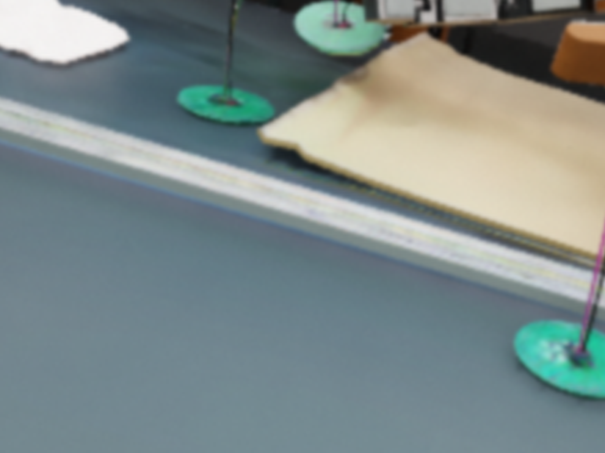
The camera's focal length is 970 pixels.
Q: What's the front-to-back distance from the point at column 142, row 390 to the point at column 84, row 211, relative to the camera in cm? Format: JSON
A: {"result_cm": 12.3}
Q: Quick one: depth of the tan sheet located at column 534, row 136 in cm? Format: JSON
A: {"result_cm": 68.1}
Q: Measure how much further back the point at column 285, row 230 is relative to the point at column 203, row 310. Report lengths in cm. Format: JSON
A: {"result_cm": 8.1}
